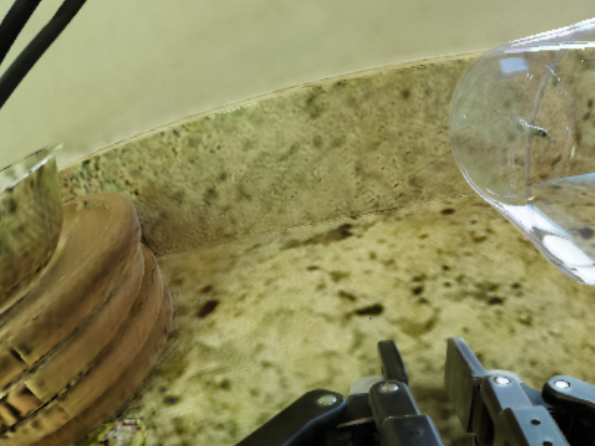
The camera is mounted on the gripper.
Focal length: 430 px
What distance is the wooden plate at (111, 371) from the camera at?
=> about 19.2 centimetres
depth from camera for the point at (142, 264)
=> about 24.2 centimetres
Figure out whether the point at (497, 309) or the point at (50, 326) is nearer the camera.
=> the point at (50, 326)
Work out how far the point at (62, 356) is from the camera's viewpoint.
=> about 16.8 centimetres
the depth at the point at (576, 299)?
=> about 18.0 centimetres
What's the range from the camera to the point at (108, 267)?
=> about 19.4 centimetres
